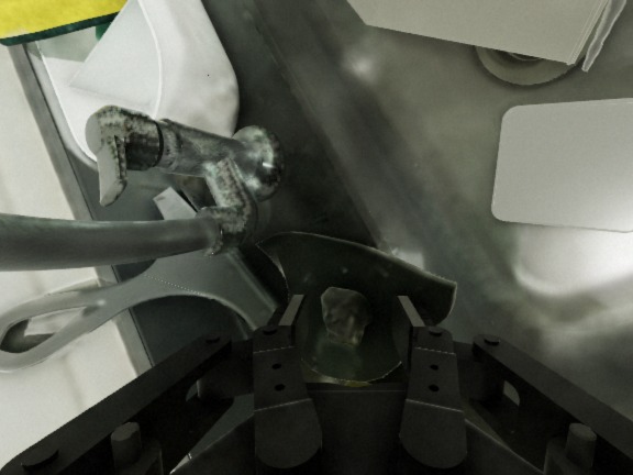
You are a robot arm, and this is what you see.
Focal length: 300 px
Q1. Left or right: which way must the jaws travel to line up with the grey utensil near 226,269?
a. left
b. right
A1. a.

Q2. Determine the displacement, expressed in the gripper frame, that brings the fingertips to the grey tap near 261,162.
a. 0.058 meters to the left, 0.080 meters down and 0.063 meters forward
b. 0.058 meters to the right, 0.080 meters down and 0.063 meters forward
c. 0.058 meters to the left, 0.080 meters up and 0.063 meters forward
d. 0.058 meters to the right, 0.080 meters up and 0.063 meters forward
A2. c.

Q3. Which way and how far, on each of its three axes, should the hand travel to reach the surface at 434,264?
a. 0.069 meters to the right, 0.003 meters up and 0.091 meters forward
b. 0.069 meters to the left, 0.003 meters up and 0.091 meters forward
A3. a.

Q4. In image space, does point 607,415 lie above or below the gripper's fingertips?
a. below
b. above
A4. a.

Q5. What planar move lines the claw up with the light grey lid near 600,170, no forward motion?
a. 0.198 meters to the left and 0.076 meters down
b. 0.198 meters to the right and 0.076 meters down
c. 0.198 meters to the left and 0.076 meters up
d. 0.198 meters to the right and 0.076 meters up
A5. d.

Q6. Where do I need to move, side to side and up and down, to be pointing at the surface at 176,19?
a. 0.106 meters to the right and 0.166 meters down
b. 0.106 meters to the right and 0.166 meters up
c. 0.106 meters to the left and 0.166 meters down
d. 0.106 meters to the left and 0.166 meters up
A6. d.

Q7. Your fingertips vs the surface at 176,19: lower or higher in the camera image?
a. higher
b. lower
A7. b.

